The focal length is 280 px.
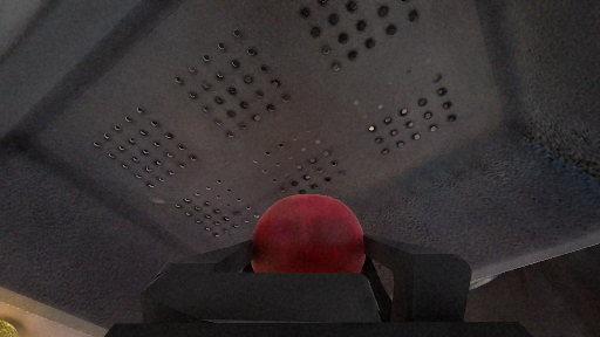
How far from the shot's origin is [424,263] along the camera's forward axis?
9.4 cm

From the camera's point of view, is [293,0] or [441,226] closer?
[293,0]

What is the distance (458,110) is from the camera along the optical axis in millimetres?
200

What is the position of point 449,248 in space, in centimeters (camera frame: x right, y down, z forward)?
(9.8, 5.3, 18.7)

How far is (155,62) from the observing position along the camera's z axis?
0.583 feet

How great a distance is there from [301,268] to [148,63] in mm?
154

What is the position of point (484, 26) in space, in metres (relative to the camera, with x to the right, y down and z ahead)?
(0.108, -0.083, 0.166)

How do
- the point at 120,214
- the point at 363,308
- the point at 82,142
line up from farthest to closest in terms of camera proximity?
the point at 120,214 → the point at 82,142 → the point at 363,308

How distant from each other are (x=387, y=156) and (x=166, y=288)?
18.1 cm

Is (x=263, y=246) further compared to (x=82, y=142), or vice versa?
(x=82, y=142)

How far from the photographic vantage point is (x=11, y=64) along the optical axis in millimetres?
100

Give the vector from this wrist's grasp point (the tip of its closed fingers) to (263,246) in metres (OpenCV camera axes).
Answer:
(-0.023, -0.007, -0.029)

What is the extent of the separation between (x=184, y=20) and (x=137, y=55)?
0.039 metres

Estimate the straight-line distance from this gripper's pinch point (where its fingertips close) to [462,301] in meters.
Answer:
0.091

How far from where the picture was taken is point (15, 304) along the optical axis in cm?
19.1

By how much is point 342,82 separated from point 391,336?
0.153 meters

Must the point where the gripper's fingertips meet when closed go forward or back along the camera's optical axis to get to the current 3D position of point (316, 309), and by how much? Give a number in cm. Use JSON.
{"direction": "back", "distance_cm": 9.4}

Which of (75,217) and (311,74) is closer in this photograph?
(311,74)

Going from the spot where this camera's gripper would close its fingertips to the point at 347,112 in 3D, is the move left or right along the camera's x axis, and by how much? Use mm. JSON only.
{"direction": "right", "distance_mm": 29}

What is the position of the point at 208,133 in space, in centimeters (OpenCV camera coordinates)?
(-6.8, -2.5, 21.0)

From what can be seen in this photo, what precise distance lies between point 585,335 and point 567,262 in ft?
0.553

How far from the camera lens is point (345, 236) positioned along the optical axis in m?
0.141

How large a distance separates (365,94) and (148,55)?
140mm

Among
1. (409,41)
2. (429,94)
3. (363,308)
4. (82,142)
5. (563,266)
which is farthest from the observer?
(563,266)

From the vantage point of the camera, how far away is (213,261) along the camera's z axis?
10.0cm

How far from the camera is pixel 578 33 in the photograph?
0.411 ft

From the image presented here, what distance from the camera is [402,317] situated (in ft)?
0.339
